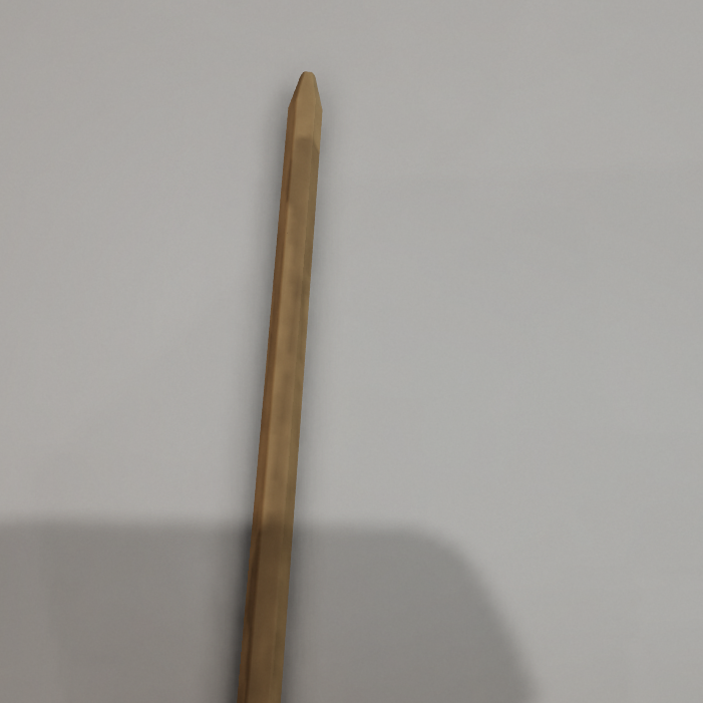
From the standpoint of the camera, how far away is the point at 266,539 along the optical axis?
0.432ft

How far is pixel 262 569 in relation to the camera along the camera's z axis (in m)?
0.130

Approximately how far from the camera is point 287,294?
0.149m

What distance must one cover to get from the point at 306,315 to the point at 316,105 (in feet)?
0.121

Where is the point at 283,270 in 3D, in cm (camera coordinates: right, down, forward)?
(-1.0, -1.2, 15.1)

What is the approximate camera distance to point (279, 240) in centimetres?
15.5

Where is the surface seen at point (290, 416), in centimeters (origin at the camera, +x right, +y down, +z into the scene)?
(-0.9, 0.9, 14.0)

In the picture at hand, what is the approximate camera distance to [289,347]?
14.5 cm

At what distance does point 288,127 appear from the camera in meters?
0.165

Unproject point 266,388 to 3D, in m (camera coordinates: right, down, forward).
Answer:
(-0.012, 0.005, 0.143)

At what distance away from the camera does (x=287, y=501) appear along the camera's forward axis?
0.135m

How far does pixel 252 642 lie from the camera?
0.411 feet

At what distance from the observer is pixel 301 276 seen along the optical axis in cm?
15.1
